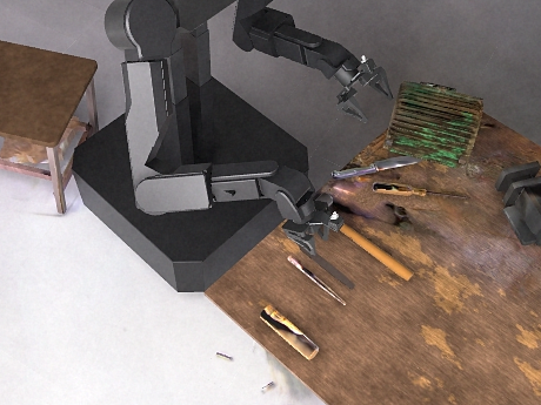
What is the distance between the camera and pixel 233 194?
1499 mm

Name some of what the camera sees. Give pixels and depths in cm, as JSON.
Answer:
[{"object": "hammer", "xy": [365, 243], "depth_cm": 162.6}, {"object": "wooden stool", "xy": [33, 99], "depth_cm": 209.3}, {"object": "dark grey metal block", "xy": [532, 222], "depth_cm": 164.0}, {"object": "amber handled screwdriver", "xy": [398, 188], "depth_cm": 172.0}, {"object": "ribbed motor housing", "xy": [427, 115], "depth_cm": 166.6}]

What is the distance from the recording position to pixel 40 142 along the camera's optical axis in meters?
2.007

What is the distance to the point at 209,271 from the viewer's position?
211.8 centimetres

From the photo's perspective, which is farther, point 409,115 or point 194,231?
point 194,231

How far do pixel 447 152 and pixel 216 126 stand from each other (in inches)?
34.53

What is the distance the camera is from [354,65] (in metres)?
1.742

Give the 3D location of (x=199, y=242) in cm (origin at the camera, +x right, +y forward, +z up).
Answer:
(-21.6, 205.5, -12.1)

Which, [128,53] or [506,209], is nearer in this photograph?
[128,53]

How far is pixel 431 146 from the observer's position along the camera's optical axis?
1688 mm

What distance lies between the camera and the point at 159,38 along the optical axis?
55.92 inches

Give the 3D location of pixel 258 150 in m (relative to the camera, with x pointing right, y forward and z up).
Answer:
(-0.041, 2.253, 0.171)

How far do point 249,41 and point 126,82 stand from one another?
56.6 centimetres

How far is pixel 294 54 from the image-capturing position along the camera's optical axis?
182.8 cm

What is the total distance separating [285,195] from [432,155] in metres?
0.475

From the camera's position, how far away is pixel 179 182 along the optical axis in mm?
1473

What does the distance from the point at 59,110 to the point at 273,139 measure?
69.3cm

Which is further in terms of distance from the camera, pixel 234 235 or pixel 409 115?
pixel 234 235
